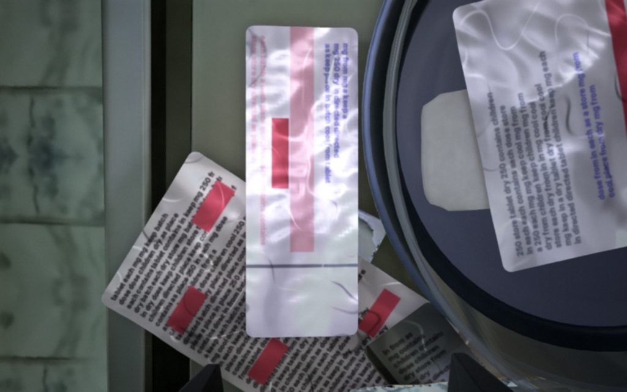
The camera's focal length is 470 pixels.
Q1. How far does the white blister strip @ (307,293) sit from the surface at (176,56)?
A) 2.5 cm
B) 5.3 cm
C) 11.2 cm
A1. C

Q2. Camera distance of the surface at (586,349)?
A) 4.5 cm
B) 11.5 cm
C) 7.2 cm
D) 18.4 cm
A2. D

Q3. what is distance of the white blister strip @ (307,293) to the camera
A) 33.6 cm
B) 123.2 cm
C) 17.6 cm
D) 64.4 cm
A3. C

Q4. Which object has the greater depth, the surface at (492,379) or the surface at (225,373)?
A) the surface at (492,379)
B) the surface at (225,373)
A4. B

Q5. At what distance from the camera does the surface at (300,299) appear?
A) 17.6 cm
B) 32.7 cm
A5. A

